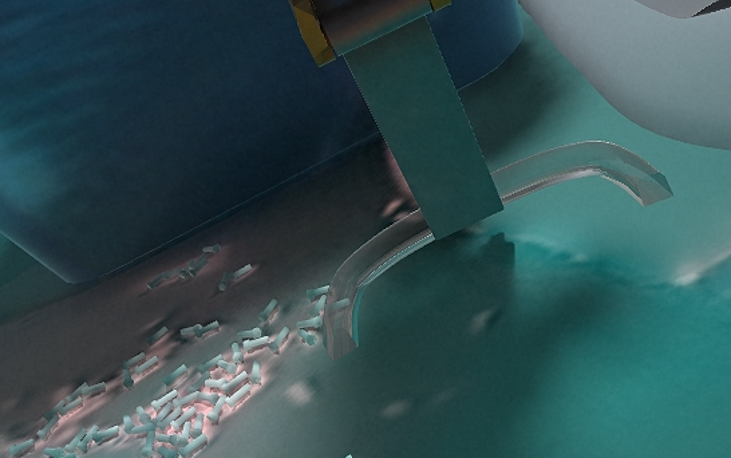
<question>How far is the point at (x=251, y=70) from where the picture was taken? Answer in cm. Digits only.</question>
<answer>29.7</answer>
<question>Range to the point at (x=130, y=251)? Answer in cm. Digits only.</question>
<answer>33.7</answer>
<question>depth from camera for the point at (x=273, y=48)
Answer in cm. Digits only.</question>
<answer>29.4</answer>
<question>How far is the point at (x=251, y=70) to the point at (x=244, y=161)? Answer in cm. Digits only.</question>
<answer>4.0</answer>
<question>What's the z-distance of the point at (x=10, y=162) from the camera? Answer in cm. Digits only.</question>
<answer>30.2</answer>
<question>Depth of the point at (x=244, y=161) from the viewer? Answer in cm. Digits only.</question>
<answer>32.1</answer>
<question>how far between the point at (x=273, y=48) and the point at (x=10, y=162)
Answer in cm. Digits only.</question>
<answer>10.7</answer>
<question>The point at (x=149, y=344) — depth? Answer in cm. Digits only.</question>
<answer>28.2</answer>
